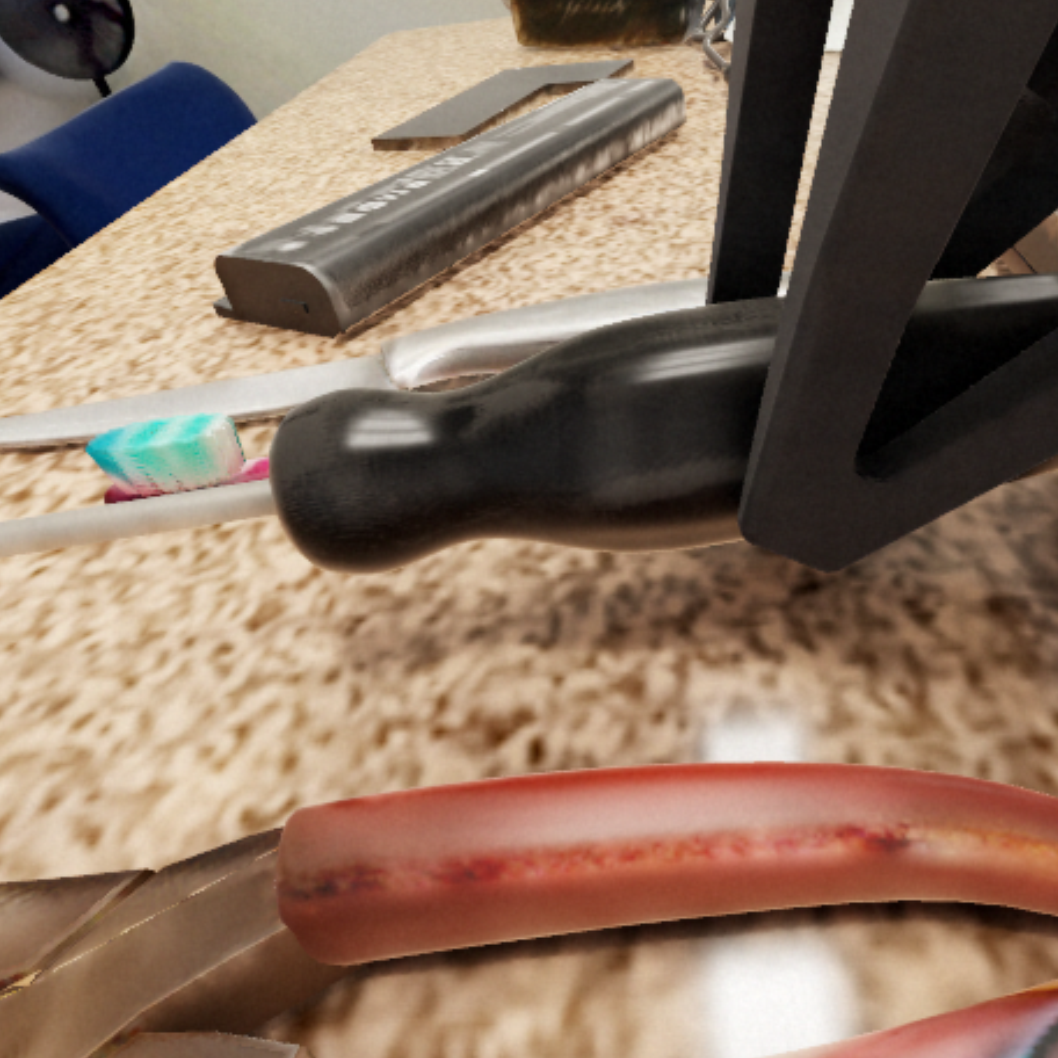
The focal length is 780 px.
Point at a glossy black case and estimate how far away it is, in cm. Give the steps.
Position in the image: (616, 1)
Endpoints: (501, 1), (705, 1)
Size in the image = 705 - 501 = 204 px
Physical size ~ 14.4 cm
Depth = focal length * physical size / size in the image = 780 * 14.4 / 204 = 55.1 cm
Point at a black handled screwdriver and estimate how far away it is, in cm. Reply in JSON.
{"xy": [671, 469], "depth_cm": 9.2}
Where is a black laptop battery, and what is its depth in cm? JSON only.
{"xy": [323, 277], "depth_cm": 20.0}
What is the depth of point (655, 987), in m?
0.08
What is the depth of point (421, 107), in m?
0.45
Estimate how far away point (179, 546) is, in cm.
14.6
